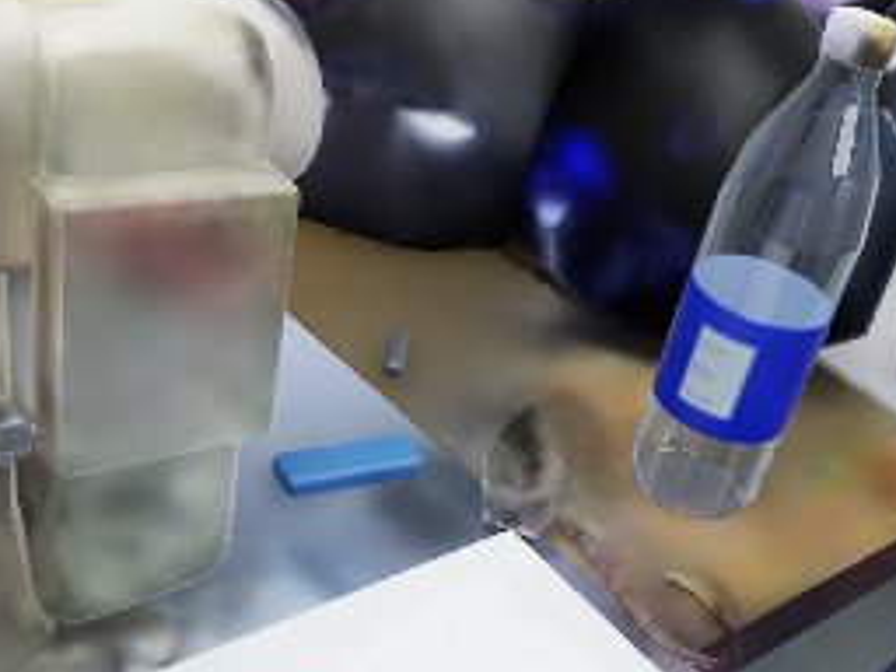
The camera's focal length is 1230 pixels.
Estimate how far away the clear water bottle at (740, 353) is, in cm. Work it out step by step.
Physical span ≈ 21.2 cm
Edges: (680, 514), (848, 66)
Span in pixels = √((848 - 680)² + (514 - 66)²) = 478 px
Distance from the camera = focal length · physical span / span in pixels = 1230 · 21.2 / 478 = 54.6 cm
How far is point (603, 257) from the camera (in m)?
0.715
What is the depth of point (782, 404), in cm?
55.9
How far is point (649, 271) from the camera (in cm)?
70.6
